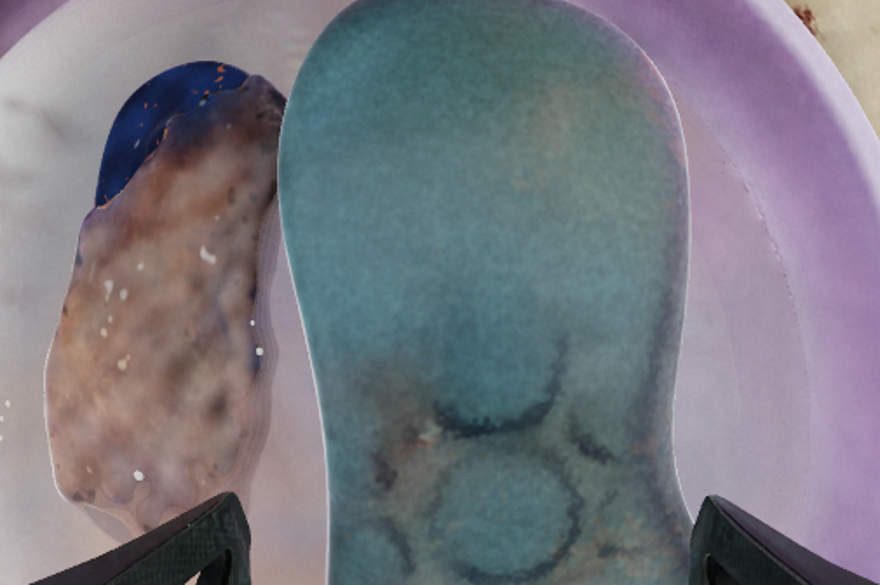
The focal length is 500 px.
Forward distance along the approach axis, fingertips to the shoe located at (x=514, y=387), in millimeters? about 21 millimeters
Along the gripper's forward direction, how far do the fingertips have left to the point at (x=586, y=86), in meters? about 0.050 meters
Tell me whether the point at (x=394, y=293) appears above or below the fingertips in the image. above
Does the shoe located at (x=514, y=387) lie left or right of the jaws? right
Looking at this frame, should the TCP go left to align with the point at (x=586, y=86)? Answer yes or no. no
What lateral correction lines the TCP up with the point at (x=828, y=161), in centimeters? right by 10.2 centimeters
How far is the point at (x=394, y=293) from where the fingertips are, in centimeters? about 5.0 centimeters
